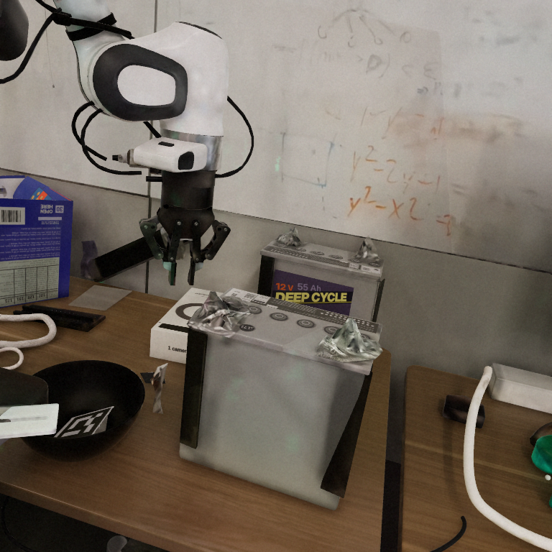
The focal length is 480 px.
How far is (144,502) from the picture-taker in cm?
58.3

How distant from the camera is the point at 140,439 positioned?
68.6cm

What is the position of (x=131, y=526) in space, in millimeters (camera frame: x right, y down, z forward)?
(-164, 284, 551)

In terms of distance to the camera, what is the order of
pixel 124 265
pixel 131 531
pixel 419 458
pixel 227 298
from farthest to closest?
pixel 124 265 > pixel 419 458 > pixel 227 298 > pixel 131 531

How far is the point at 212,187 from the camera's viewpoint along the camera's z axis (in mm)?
697

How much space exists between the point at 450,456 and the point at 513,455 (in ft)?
0.354

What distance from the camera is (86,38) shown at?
25.42 inches

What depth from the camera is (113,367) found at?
2.383 ft

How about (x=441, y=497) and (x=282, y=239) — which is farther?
(x=282, y=239)

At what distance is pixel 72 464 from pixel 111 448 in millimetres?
53

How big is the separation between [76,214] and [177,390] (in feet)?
2.044

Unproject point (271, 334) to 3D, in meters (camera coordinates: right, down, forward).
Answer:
(-0.006, 0.071, 0.586)

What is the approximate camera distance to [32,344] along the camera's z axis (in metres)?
0.873

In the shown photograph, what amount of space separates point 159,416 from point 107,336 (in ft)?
0.923

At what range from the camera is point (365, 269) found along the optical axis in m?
0.903

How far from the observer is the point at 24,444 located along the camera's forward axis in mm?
649

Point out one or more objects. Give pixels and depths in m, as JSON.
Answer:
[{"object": "grey battery", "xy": [299, 414], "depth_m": 0.582}, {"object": "grey rectangular sheet", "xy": [95, 296], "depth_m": 1.119}, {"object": "thick white rope", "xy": [34, 342], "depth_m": 0.875}, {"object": "crumpled silvery wrapper", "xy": [158, 376], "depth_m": 0.775}]

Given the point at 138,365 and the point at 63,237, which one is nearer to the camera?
the point at 138,365
